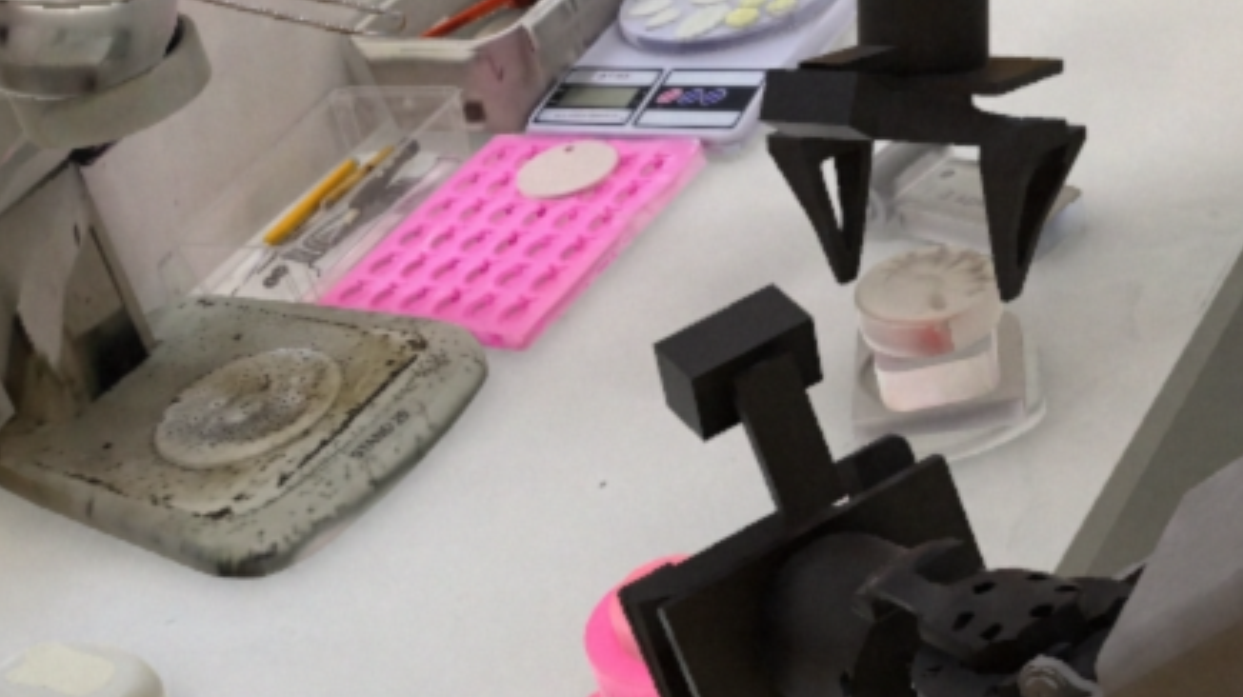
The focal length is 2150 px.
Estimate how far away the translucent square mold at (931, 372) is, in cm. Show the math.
True size ≈ 5.3 cm
Edges: (878, 382), (997, 362)
Size in the image = sqrt((997 - 878)^2 + (382 - 362)^2) = 121 px
Depth = focal length * true size / size in the image = 2150 * 5.3 / 121 = 94.2 cm
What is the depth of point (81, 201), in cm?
115.1
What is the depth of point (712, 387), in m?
0.619
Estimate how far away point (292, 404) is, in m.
1.111
